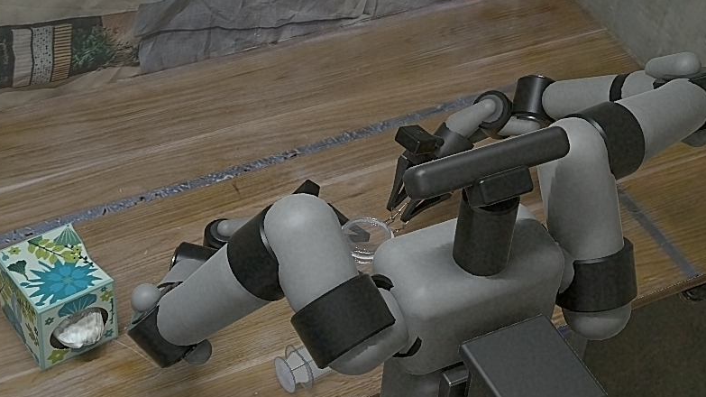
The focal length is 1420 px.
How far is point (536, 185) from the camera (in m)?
2.214
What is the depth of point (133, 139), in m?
2.193
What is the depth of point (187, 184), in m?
2.134
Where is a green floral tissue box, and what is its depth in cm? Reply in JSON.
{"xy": [63, 284], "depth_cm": 181.4}
